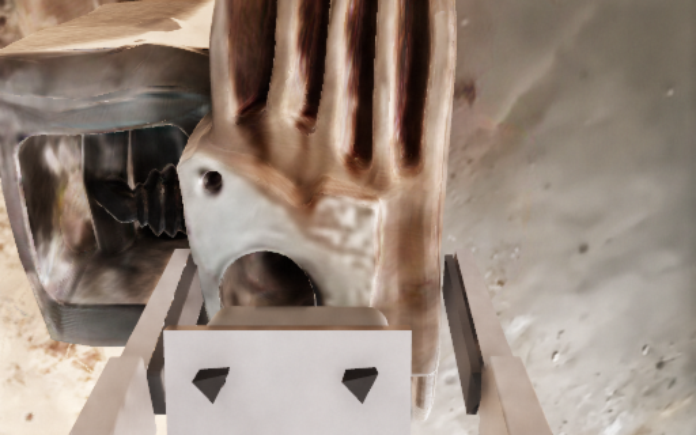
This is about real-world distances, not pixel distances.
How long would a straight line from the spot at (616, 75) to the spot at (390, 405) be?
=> About 0.424 meters apart.
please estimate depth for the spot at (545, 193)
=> Maybe 0.466 meters.
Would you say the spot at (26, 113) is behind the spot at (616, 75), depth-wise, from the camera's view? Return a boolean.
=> False
